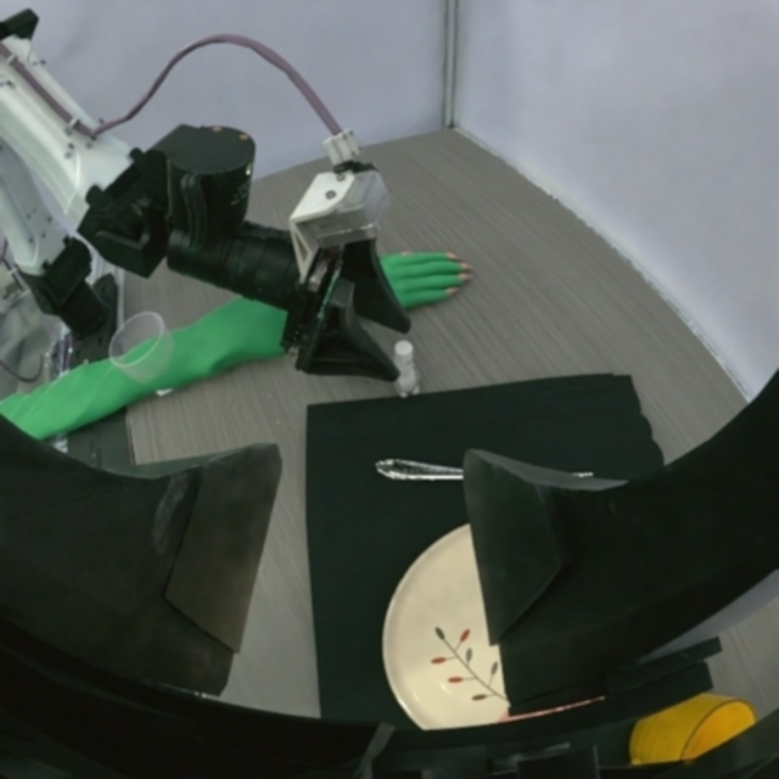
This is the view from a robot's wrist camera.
(1) fingertips to the silver fork at <405, 472> under 49cm?
Solution: yes
(2) What lateral offset separates the clear cup at <127, 335> from the gripper's fingertips? Round it. Reply in plain English.
Solution: I'd say 29cm to the left.
(3) Please find the distance between the spot at <696, 437> and the gripper's fingertips. Round it. Reply in plain English.
Solution: Around 43cm, I'd say.
